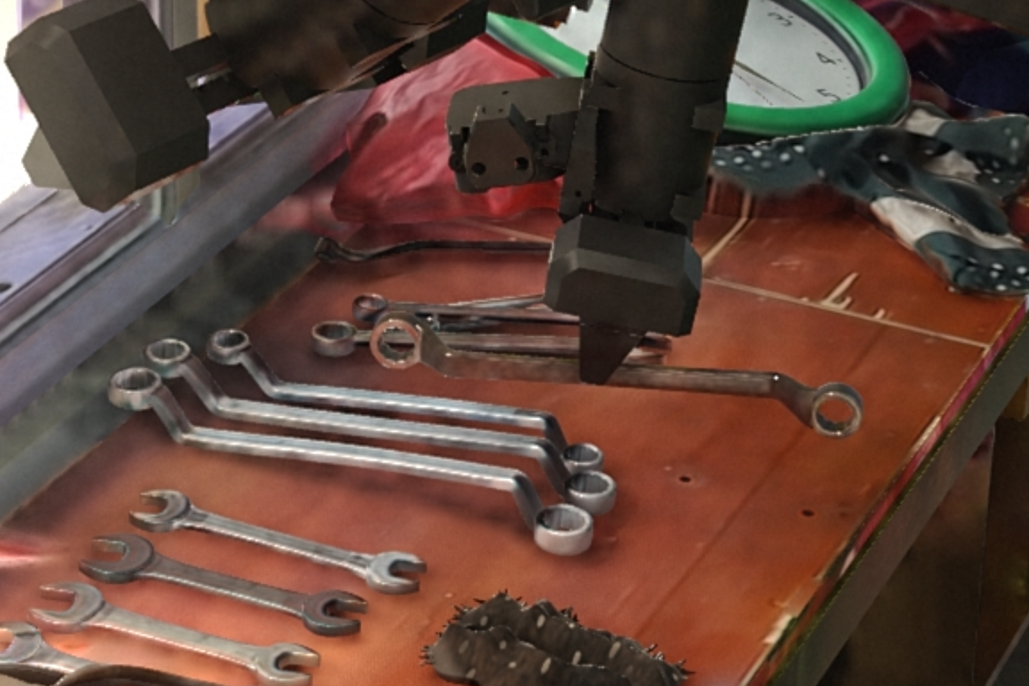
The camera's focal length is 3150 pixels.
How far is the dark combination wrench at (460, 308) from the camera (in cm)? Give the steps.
Physical span ≈ 9.7 cm
Edge pixels: (352, 307), (546, 309)
Span in pixels = √((546 - 352)² + (309 - 307)²) = 194 px
Distance from the camera = focal length · physical span / span in pixels = 3150 · 9.7 / 194 = 157.5 cm
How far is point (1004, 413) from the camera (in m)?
1.726
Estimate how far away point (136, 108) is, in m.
0.968
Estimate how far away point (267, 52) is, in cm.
100.0
